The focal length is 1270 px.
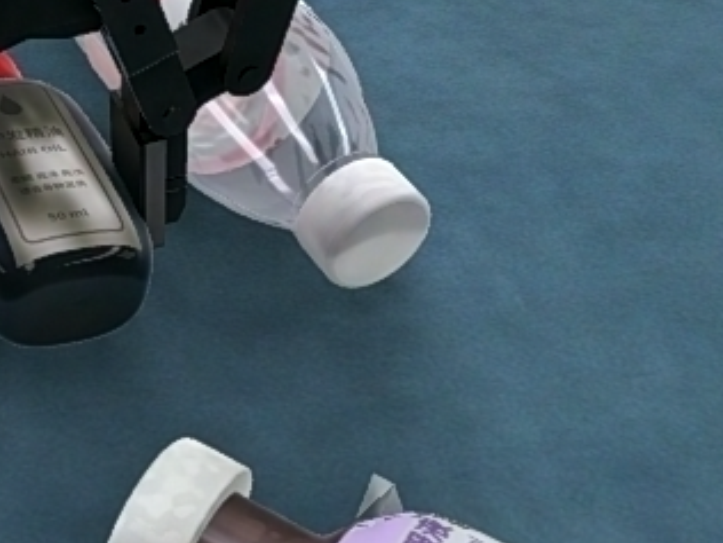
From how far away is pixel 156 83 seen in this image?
28.0 centimetres

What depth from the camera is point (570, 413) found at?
1.192 feet

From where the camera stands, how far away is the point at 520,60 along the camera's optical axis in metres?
0.486

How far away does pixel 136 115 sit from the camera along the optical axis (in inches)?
11.57

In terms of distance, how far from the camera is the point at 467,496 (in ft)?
1.100

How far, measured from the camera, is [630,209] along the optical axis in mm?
433

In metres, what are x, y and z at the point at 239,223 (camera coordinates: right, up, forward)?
(-0.038, 0.015, 0.395)

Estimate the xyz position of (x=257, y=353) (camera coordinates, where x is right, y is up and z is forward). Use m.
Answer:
(-0.029, -0.023, 0.357)

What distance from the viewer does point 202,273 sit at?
0.376 meters

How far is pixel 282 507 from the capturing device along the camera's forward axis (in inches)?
12.60

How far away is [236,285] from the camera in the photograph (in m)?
0.375

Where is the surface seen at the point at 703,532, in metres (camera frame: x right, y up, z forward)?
(0.082, -0.065, 0.342)
